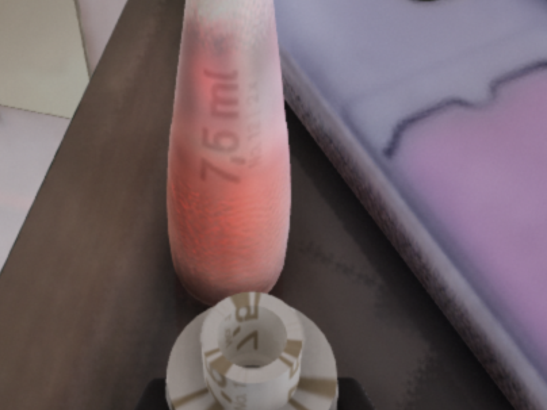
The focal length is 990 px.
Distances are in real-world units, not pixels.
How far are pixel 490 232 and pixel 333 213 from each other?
0.104ft

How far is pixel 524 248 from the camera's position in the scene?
0.654 feet

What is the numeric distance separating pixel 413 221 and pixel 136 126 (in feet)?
0.217

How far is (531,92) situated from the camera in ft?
0.734

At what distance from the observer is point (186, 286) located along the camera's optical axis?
0.617 ft

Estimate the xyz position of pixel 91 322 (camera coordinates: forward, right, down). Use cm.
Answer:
(18.8, -3.5, 2.3)

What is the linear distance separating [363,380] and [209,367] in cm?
8.3

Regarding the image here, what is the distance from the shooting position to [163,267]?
0.196 m

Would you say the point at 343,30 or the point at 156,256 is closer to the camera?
the point at 156,256

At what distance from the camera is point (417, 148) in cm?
21.3

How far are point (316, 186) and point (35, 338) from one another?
66 millimetres

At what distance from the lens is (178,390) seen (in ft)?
0.369

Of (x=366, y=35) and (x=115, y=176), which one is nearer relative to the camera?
(x=115, y=176)

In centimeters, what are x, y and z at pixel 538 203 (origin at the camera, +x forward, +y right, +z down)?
(20.6, 5.4, 0.0)

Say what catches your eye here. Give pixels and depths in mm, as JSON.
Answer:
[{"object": "coral polish bottle", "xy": [222, 119], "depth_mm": 148}]

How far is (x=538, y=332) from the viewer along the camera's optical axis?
188 millimetres

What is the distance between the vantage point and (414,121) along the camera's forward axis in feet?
0.714
